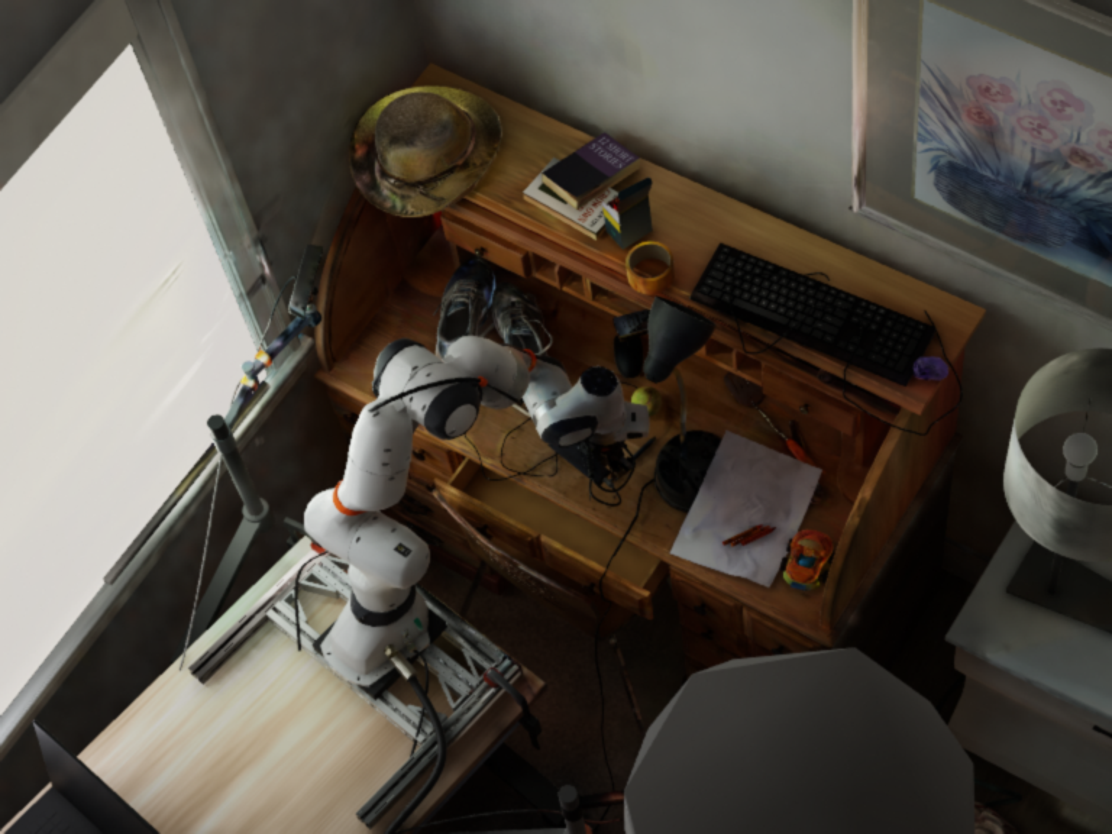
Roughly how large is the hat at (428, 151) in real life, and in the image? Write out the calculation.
Real size ~ 30.4 cm
Edges: (349, 151), (497, 151)
Size in the image = 497 - 349 = 148 px
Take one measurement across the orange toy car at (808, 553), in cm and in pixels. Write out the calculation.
Real size ~ 12.3 cm
Edges: (798, 588), (816, 530)
Size in the image = sqrt((816 - 798)**2 + (588 - 530)**2) = 61 px
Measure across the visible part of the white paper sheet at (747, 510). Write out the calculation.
Real size ~ 26.3 cm
Edges: (721, 571), (773, 450)
Size in the image = sqrt((773 - 721)**2 + (571 - 450)**2) = 132 px
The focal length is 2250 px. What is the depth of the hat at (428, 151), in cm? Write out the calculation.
Distance = focal length * real size / size in the image = 2250 * 30.4 / 148 = 462.2 cm
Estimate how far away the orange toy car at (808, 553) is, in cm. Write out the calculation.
Distance = focal length * real size / size in the image = 2250 * 12.3 / 61 = 453.7 cm
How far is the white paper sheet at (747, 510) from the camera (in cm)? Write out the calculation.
Distance = focal length * real size / size in the image = 2250 * 26.3 / 132 = 448.3 cm
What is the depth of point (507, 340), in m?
4.65
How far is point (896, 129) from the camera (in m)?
3.90
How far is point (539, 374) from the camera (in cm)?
427.3
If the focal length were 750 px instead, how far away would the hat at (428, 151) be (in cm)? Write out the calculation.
Distance = focal length * real size / size in the image = 750 * 30.4 / 148 = 154.1 cm
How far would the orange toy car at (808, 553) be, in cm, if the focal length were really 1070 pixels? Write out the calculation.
Distance = focal length * real size / size in the image = 1070 * 12.3 / 61 = 215.8 cm
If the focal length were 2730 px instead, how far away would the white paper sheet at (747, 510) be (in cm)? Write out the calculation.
Distance = focal length * real size / size in the image = 2730 * 26.3 / 132 = 543.9 cm
